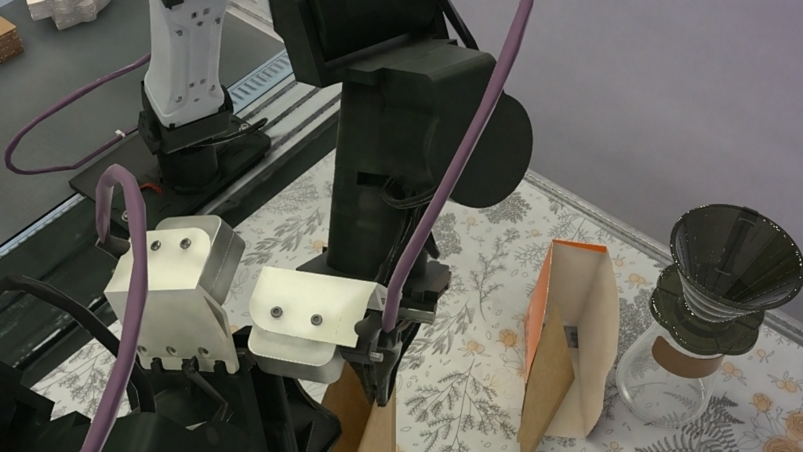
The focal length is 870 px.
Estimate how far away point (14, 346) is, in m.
0.838
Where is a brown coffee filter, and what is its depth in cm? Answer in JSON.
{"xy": [555, 362], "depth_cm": 79.7}
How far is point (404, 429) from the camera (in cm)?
80.6
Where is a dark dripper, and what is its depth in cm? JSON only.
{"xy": [706, 308], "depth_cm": 69.8}
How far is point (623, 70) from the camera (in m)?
0.918
